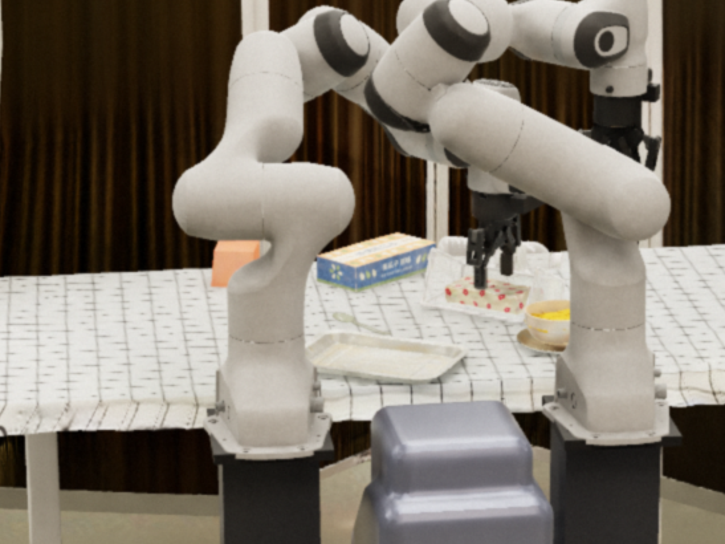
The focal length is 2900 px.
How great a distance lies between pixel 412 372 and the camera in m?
4.459

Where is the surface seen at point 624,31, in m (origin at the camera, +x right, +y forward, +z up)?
(0.397, 4.395, 0.364)

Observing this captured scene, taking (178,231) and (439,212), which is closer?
(178,231)

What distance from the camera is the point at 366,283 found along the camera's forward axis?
16.050 ft

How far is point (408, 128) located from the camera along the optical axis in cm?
410.0

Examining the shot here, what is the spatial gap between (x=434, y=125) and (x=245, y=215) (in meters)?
0.293

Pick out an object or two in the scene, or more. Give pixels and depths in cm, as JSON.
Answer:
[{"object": "shallow rectangular tray", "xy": [385, 357], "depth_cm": 453.0}]

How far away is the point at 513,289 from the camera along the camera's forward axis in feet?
15.644

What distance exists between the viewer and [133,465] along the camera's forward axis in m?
5.412

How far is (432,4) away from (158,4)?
3.847 ft

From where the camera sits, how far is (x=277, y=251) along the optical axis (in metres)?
4.099

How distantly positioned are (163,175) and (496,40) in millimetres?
1165

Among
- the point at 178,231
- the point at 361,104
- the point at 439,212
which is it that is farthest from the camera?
the point at 439,212

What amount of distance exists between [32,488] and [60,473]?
0.742 m

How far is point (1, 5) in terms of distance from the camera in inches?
201.56

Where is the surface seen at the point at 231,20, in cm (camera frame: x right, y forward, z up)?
(-23.2, 514.4, 44.3)

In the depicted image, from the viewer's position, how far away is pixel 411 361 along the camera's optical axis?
4.510 meters
